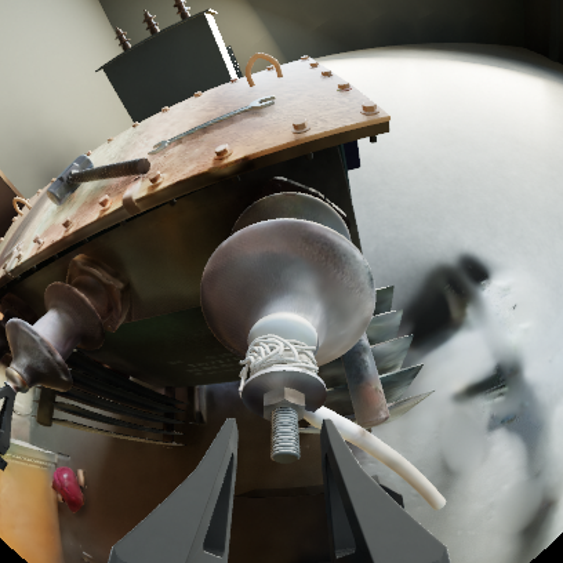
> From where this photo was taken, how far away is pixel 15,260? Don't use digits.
Three hundred seventy millimetres.
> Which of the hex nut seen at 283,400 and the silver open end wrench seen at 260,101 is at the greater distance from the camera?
The silver open end wrench.
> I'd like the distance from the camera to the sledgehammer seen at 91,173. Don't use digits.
Three hundred fifty-nine millimetres.
